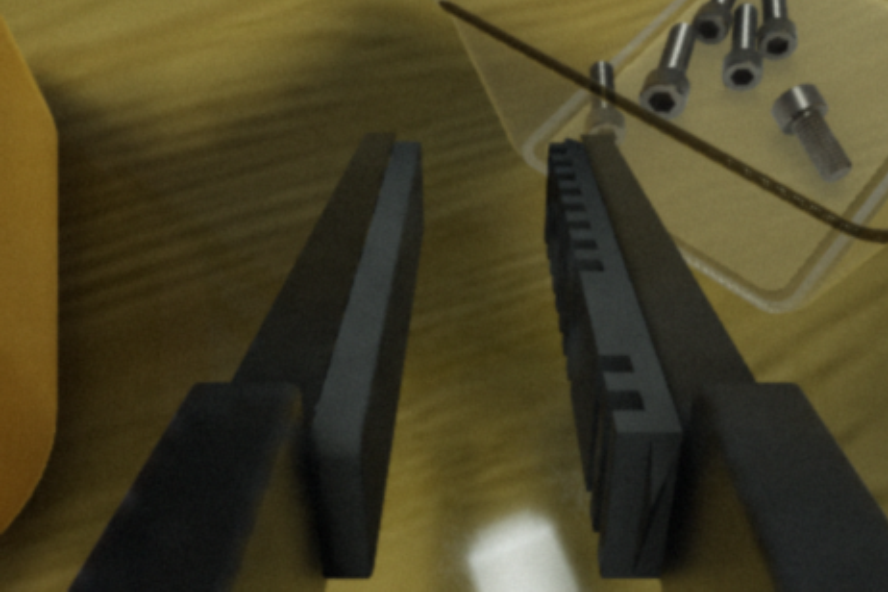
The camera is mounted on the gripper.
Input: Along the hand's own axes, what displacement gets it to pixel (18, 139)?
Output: 10 cm to the left, 2 cm down, 8 cm forward
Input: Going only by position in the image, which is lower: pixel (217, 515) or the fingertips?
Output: pixel (217, 515)
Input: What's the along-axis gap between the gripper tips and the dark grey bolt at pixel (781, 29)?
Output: 12 cm
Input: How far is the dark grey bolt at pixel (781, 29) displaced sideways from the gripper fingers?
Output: 8 cm to the right
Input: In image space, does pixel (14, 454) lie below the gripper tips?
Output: yes
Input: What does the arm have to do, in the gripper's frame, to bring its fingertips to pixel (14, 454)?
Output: 9 cm to the left, 7 cm down, 3 cm forward
